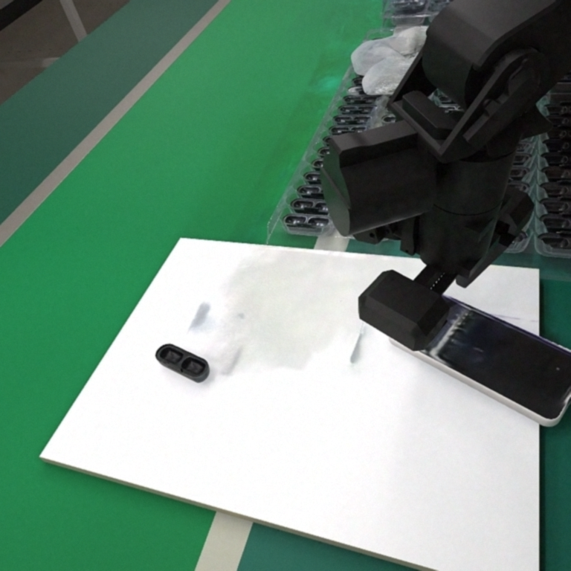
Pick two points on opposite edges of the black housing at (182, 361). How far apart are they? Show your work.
Physical size ≈ 2.5 cm
Edges: (177, 373), (188, 351)
Size in pixels = √((188 − 177)² + (373 − 351)²) = 25 px
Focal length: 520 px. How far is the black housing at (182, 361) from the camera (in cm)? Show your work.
Distance from the camera = focal length × physical size ÷ size in pixels = 520 × 2.5 ÷ 25 = 52.0 cm
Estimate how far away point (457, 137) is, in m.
0.303
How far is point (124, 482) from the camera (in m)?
0.480
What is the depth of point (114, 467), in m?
0.487
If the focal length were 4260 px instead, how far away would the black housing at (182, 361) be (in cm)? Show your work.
Distance from the camera = focal length × physical size ÷ size in pixels = 4260 × 2.5 ÷ 25 = 426.0 cm
